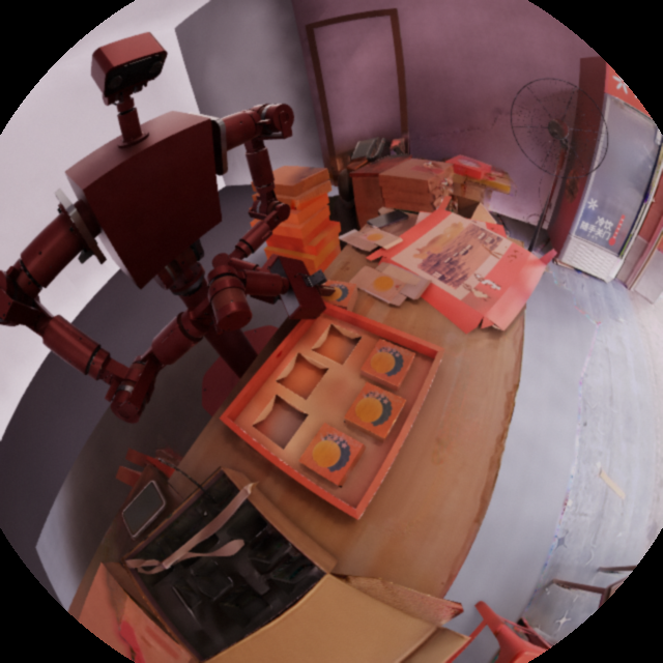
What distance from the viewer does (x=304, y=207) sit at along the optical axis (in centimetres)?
140.5

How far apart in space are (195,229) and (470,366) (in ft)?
2.397

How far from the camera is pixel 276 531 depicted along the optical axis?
1.127ft

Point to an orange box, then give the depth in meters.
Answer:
(366,418), 0.453 meters

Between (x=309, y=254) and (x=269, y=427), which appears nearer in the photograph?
(x=269, y=427)

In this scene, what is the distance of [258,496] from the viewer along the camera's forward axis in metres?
0.399

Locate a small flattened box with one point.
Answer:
[378,288]

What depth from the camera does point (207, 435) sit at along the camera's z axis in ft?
1.724

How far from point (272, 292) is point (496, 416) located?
0.525 metres

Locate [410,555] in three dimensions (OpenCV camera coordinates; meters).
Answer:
(0.137, 0.389, 0.330)

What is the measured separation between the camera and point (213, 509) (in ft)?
1.231

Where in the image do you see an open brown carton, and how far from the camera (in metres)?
(372, 612), 0.239 metres

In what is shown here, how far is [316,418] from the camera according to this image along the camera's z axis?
1.612ft

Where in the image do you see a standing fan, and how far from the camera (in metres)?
(552, 130), 0.818 metres

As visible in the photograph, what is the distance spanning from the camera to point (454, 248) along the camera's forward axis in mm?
752

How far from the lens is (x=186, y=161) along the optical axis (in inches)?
15.91

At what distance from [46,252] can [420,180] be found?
155.9 cm

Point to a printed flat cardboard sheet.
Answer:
(484, 272)

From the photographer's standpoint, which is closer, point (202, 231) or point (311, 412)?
point (311, 412)

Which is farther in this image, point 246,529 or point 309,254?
point 309,254

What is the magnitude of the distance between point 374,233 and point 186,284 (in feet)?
2.079

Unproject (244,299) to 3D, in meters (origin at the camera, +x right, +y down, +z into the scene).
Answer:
(-0.140, -0.051, 0.413)
